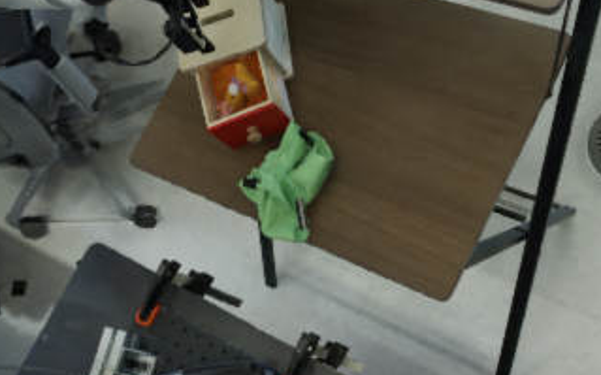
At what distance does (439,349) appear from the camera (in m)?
1.647

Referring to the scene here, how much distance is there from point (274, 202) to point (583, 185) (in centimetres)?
91.4

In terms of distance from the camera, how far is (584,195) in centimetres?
165.4

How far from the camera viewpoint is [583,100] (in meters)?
1.745

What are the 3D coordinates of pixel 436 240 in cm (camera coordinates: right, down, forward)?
(20.0, 7.8, 101.9)

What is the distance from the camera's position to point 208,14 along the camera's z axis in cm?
119.1

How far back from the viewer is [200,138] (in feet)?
4.104

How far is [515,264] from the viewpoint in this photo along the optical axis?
65.13 inches

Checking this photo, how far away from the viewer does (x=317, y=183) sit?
110.5 cm

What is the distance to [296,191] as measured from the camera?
3.636 feet

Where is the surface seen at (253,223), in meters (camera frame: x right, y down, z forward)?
(-0.125, 0.103, 1.973)
